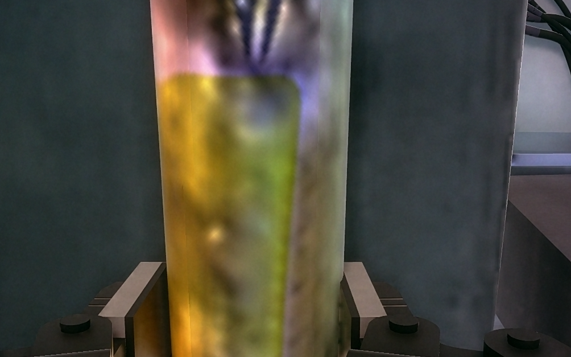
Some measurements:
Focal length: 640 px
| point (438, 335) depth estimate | 11 cm |
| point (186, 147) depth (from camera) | 12 cm |
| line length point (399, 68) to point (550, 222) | 52 cm |
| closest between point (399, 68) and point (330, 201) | point (330, 201) |
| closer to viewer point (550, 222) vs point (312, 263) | point (312, 263) |
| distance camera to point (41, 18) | 14 cm |
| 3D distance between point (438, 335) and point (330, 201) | 3 cm |
